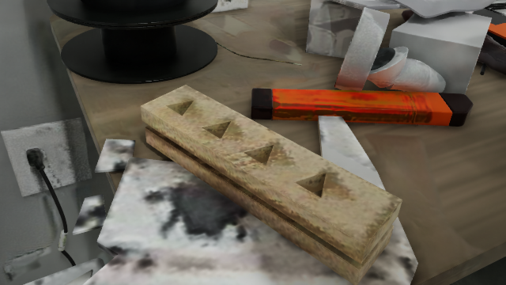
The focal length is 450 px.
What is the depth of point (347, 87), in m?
0.50
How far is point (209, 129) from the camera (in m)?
0.37
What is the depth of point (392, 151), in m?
0.43
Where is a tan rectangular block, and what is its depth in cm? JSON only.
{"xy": [300, 211], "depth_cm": 29.8}
